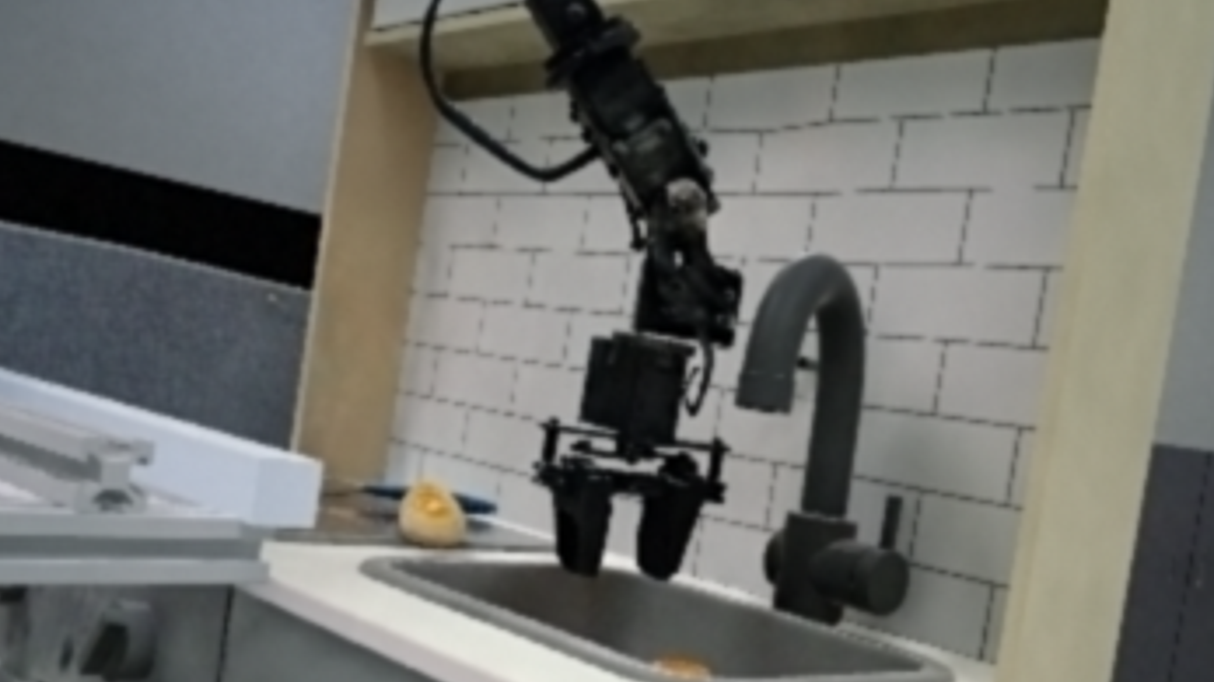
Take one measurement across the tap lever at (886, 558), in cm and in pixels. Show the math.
Actual size ≈ 4.6 cm
Edges: (868, 615), (898, 525)
Size in the image = √((898 − 868)² + (615 − 525)²) = 95 px
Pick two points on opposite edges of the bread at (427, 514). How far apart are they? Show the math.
Actual size ≈ 3.4 cm
Edges: (398, 514), (465, 514)
Size in the image = 465 − 398 = 67 px
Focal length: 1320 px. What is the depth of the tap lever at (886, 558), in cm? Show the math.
Depth = focal length × actual size ÷ size in the image = 1320 × 4.6 ÷ 95 = 63.9 cm
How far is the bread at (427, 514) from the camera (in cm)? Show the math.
Depth = focal length × actual size ÷ size in the image = 1320 × 3.4 ÷ 67 = 67.0 cm
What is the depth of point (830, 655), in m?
0.608
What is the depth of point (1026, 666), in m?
0.529
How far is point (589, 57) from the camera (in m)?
0.567
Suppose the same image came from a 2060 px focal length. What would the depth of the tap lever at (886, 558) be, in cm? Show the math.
Depth = focal length × actual size ÷ size in the image = 2060 × 4.6 ÷ 95 = 99.7 cm
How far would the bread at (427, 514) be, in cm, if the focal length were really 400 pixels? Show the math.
Depth = focal length × actual size ÷ size in the image = 400 × 3.4 ÷ 67 = 20.3 cm
